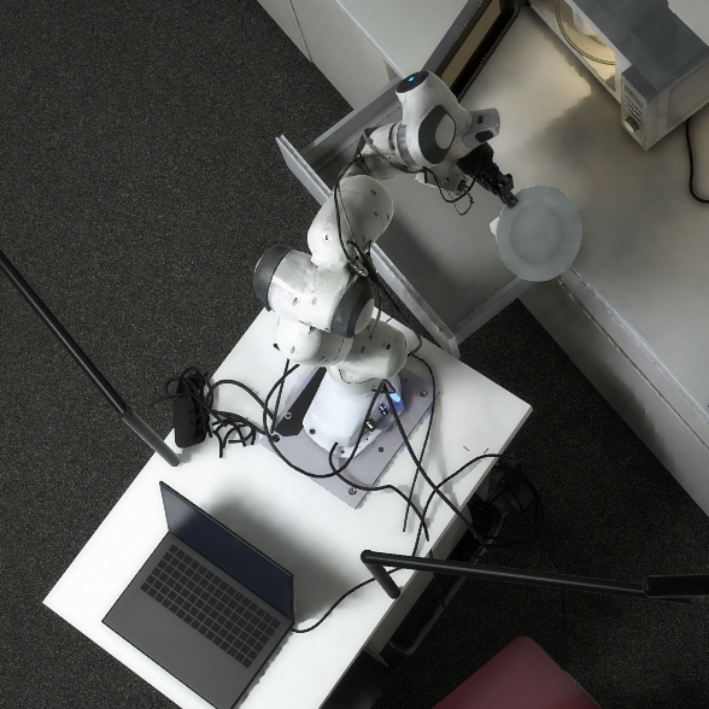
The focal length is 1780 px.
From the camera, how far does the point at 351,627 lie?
11.680 ft

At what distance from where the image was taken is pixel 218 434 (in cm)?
371.7

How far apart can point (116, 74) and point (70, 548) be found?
1311mm

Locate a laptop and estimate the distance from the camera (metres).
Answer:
[182,601], 3.608 metres

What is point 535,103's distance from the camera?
3.687 meters

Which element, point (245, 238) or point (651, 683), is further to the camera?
point (245, 238)

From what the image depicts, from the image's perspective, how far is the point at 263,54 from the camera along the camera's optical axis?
4.825 meters

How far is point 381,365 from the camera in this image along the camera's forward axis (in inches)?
130.63

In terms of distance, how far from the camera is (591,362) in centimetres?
410.9

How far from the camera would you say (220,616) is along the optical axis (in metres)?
3.587

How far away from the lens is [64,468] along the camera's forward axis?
455.9cm

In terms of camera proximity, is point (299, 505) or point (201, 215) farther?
point (201, 215)

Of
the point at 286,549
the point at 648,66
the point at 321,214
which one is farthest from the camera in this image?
the point at 286,549

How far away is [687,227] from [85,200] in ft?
6.070

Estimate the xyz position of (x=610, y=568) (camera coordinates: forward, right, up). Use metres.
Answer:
(4.281, 0.615, -0.513)

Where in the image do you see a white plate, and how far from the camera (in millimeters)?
(548, 212), 3511 millimeters

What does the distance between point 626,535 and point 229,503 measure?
3.644ft

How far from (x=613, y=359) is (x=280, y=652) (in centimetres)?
96.9

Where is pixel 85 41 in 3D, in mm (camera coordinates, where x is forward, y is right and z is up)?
(4918, -743, 863)
